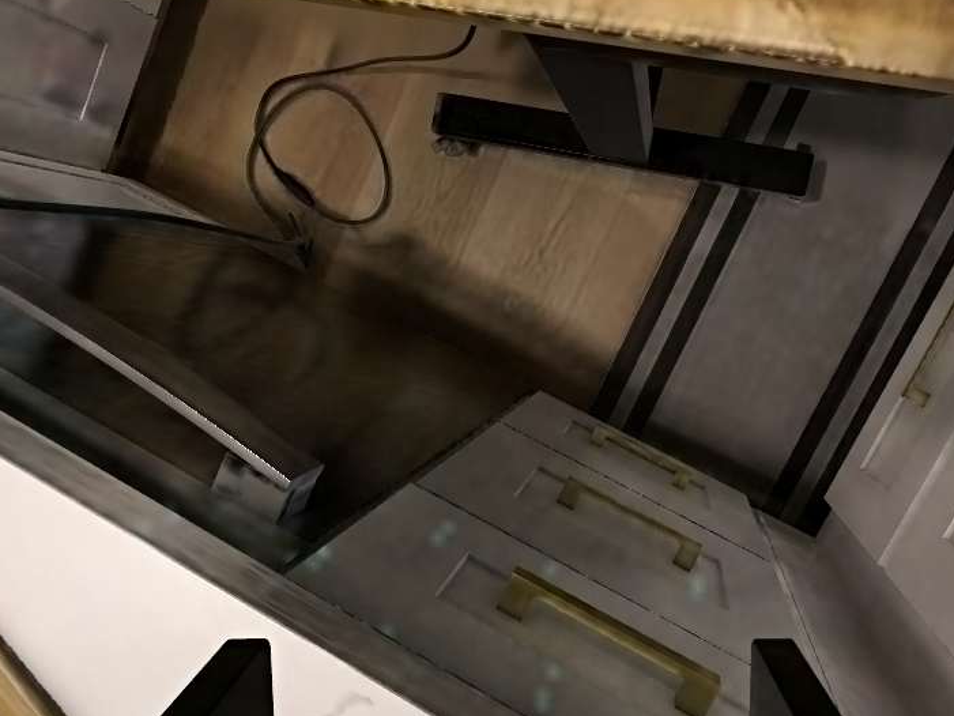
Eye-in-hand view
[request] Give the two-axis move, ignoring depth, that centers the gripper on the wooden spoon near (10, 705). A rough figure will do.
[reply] 10 inches left / 5 inches down
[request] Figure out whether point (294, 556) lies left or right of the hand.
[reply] left
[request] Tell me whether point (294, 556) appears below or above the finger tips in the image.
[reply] above
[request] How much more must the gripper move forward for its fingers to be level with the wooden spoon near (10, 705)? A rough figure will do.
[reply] 7 inches
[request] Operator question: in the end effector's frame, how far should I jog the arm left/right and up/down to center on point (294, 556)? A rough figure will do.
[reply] 6 inches left / 4 inches down
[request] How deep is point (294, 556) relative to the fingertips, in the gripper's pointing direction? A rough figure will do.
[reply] 10 inches
